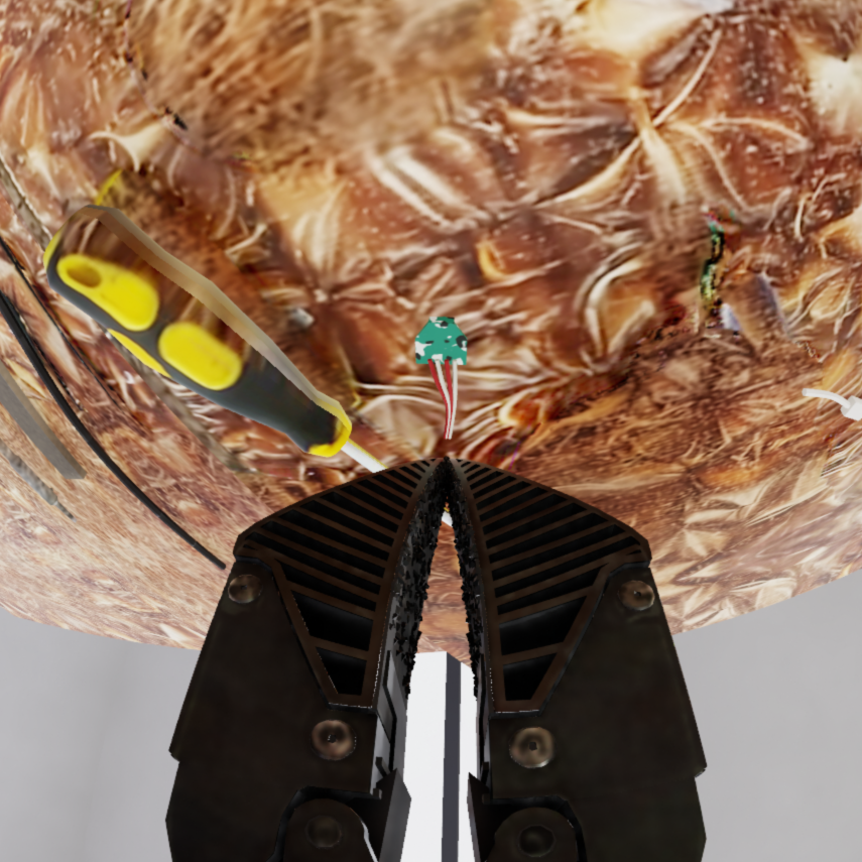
the black cord side relative to gripper (left/right):
left
planar TCP move to the small green circuit board at column 445, row 345:
left by 1 millimeter; up by 8 millimeters
end effector tip to the spot at pixel column 81, row 223 distance:
109 millimeters
